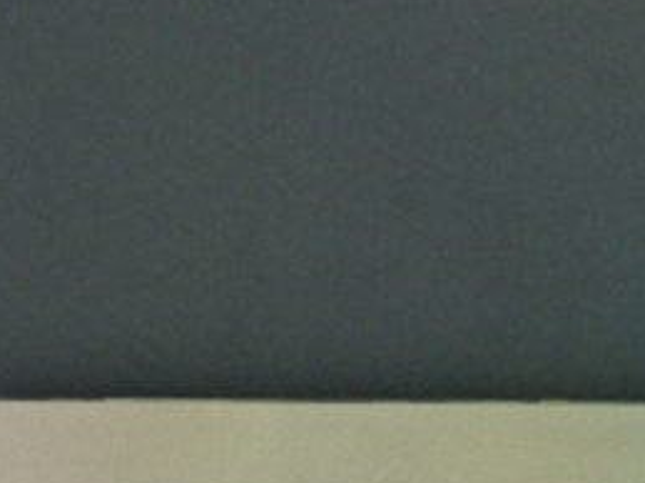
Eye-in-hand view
The distance between the lens and the surface at (317, 290) is 0.144 m.
The range from the camera to the surface at (315, 436) is 0.138 m.
The 3D distance between the surface at (618, 285) and the surface at (315, 436) comes to 0.037 m.
The distance between the lens and the surface at (43, 143) is 0.146 m.
distance from the surface at (379, 21) to the surface at (481, 327) is roughly 0.035 m
The surface at (618, 285) appears at a camera distance of 0.142 m.
